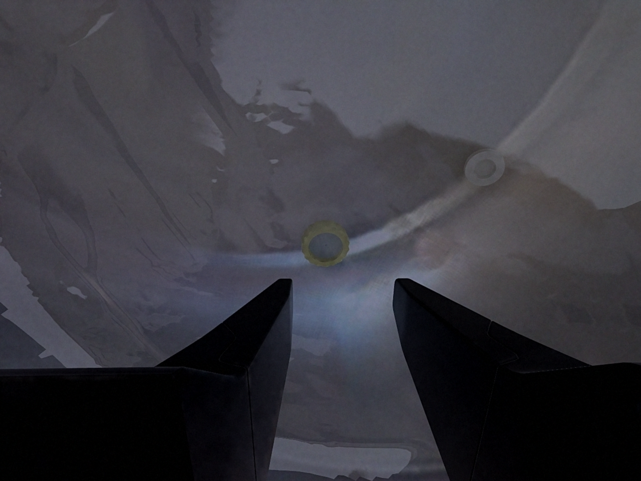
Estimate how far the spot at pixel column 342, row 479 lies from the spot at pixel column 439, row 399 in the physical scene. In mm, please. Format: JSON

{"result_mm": 92}

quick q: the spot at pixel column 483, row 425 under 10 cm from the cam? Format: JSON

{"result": true}

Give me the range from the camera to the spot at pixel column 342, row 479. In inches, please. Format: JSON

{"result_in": 5.7}

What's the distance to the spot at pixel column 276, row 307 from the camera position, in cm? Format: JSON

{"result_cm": 8.3}

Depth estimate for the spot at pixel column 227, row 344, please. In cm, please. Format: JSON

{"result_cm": 6.5}

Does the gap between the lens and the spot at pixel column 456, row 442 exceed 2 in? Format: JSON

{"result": true}

